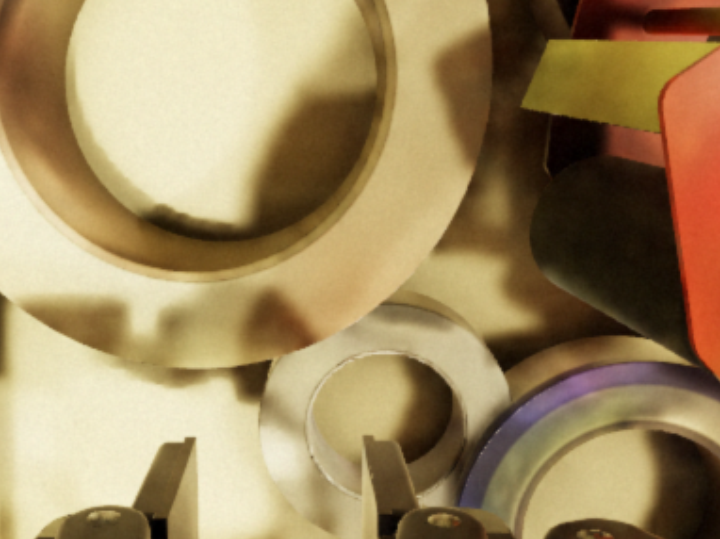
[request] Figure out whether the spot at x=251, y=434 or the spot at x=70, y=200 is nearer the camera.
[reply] the spot at x=70, y=200
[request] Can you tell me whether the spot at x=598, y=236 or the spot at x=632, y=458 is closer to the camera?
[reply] the spot at x=598, y=236
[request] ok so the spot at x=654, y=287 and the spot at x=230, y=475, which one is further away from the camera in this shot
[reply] the spot at x=230, y=475
